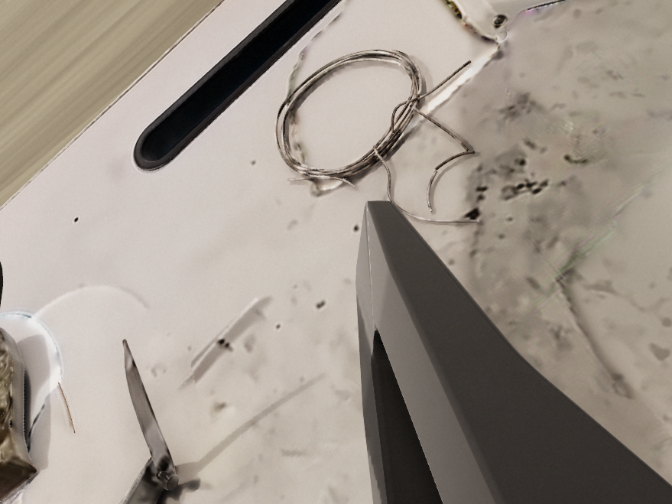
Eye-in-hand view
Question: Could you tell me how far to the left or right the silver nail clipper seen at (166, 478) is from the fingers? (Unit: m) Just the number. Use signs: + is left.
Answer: 0.014

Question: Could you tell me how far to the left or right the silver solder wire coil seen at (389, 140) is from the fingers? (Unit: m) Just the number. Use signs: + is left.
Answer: -0.050

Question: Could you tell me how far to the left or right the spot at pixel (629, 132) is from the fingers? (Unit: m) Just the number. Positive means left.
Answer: -0.103

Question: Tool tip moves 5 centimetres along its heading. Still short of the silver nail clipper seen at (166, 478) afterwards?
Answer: no

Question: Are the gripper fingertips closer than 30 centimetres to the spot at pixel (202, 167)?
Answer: yes

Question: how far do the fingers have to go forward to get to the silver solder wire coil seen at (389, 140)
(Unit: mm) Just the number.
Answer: 114

